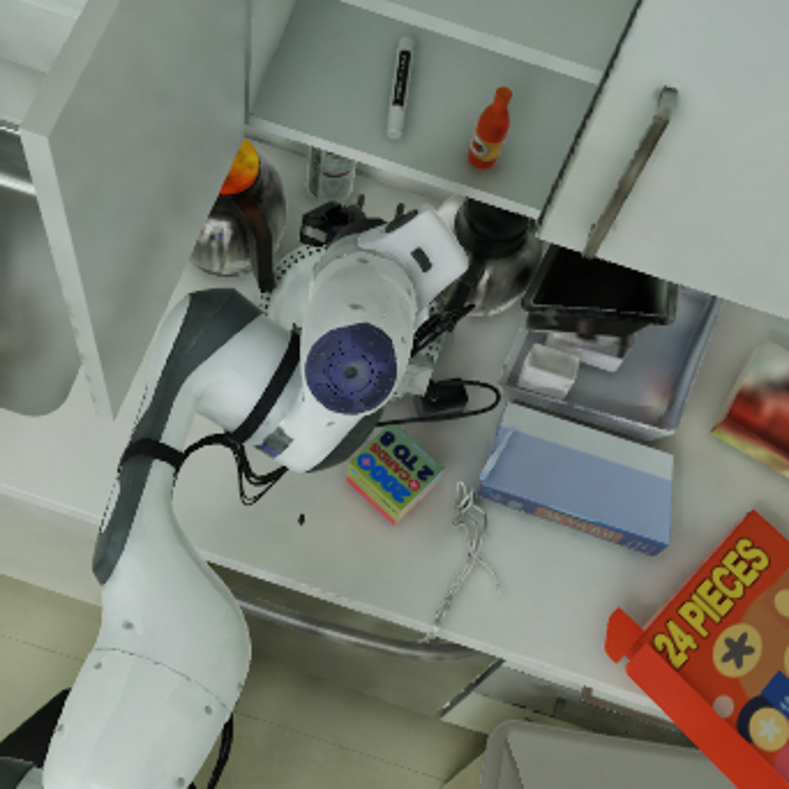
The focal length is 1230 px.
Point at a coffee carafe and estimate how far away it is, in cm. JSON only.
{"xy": [238, 231], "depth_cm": 164.2}
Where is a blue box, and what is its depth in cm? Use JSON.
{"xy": [524, 469], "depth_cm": 163.6}
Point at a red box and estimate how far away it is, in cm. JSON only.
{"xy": [720, 649], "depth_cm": 158.5}
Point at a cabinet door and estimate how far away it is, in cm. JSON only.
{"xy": [787, 51], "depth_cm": 94.8}
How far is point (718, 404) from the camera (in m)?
1.771
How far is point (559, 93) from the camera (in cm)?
132.2
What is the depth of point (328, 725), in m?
2.401
